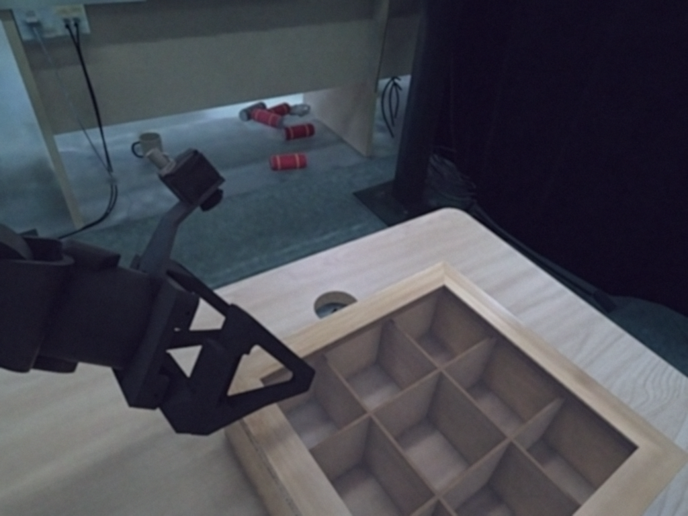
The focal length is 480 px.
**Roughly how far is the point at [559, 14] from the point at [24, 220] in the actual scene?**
1.72 m.

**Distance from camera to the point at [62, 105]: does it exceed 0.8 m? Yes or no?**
Yes.

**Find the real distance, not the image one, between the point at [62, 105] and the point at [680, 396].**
1.55 m.

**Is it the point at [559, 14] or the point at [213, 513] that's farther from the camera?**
The point at [559, 14].

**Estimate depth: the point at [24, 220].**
1.58 m.

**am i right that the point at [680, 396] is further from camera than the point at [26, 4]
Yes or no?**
No.

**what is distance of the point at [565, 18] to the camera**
1.27 m.

